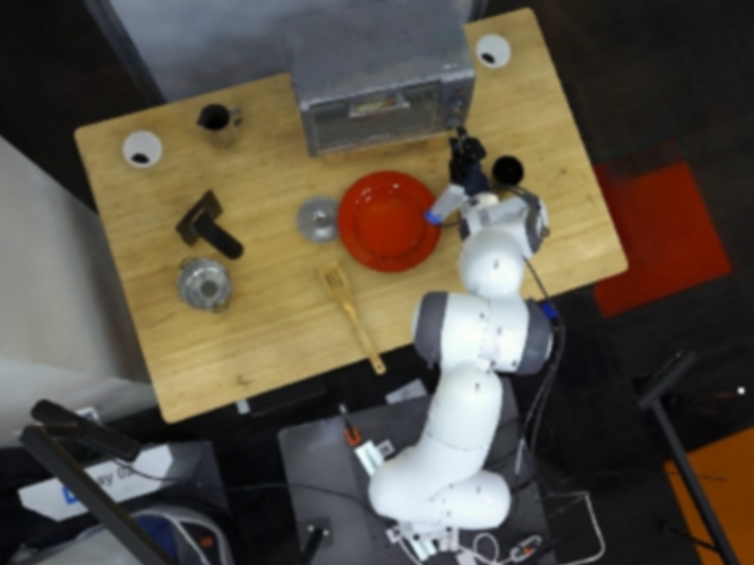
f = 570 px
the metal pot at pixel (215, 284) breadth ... 0.12 m
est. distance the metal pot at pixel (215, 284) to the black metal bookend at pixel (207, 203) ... 0.19 m
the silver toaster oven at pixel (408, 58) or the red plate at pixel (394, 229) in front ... the silver toaster oven
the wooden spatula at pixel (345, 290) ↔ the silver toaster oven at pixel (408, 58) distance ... 0.53 m
